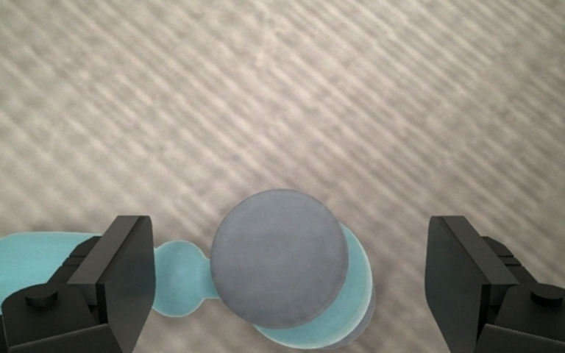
Getting the TCP in line with pixel 4,265 takes 8.7cm to the left and 2.1cm down.
The TCP reaches pixel 47,260 after a tool-frame translation of 7.3cm to the left, 1.9cm down and 3.8cm forward.
The fingertips will meet pixel 313,337 after a gripper-frame move of 0.6cm to the right, 2.8cm down and 1.0cm forward.
The gripper's remaining advance to be level with pixel 4,265 is 4.0cm.
